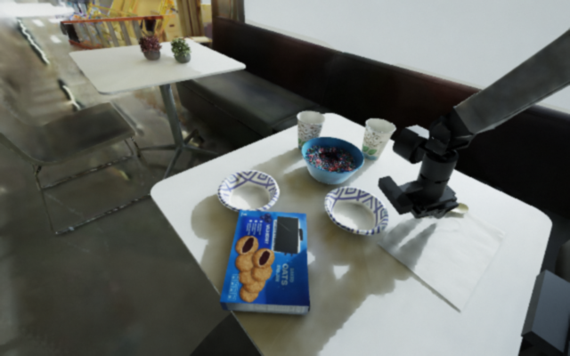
Q1. Can you see whether the blue snack box seen at (273,256) or the chair seen at (52,137) is farther from the camera?
A1. the chair

Q2. Taking depth into account, what's the distance between the blue snack box seen at (273,256) and the white paper towel seen at (436,257)?
A2. 35.4 centimeters

Q3. Is the blue bowl seen at (331,179) or is the burgundy plant seen at (150,50) the farther one from the camera?
A3. the burgundy plant

Q4. Is the white paper towel seen at (436,257) less than 86 centimeters out from the lens?
A4. yes

Q5. Is it the case that the point at (214,193) is closer to the camera than the point at (325,285)?
A5. no

Q6. Estimate the true distance between the chair seen at (52,137) and the blue bowl seen at (331,179).
A6. 161.2 centimeters

Q7. Which is further into the scene, the point at (234,83) or the point at (90,326)?
A7. the point at (234,83)

